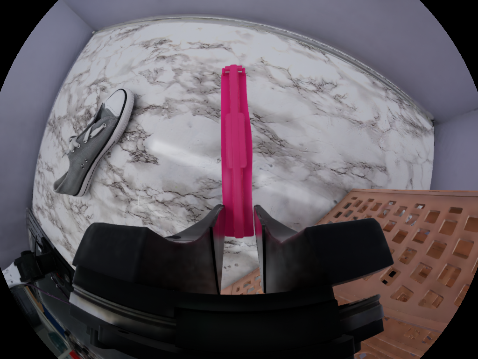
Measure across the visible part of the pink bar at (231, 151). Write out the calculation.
True span: about 2.7 cm
Edges: (221, 151), (252, 151)
Apparent span = 252 - 221 = 31 px
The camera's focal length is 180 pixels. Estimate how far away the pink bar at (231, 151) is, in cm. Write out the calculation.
Depth = focal length * true span / apparent span = 180 * 2.7 / 31 = 15.7 cm
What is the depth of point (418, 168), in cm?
23.4
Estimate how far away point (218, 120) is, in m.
0.267
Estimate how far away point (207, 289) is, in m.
0.078
